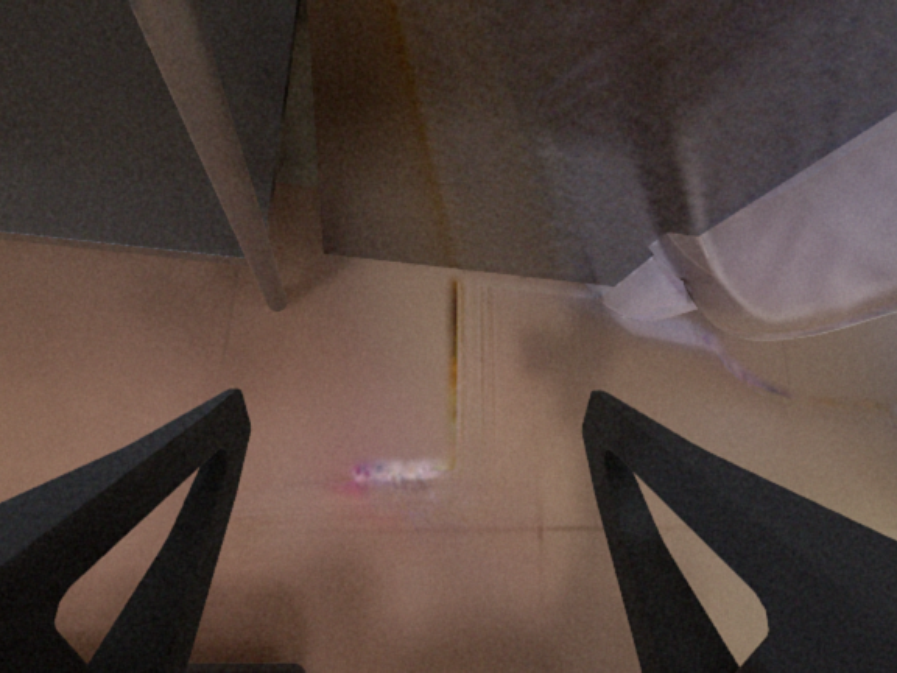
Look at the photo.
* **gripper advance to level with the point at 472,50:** 40.5 centimetres.
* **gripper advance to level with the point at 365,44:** 40.6 centimetres.
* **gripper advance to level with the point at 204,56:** 27.8 centimetres.
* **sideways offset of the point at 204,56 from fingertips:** 14.7 centimetres left.
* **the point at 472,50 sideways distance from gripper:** 4.7 centimetres right.
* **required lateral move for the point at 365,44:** Left.
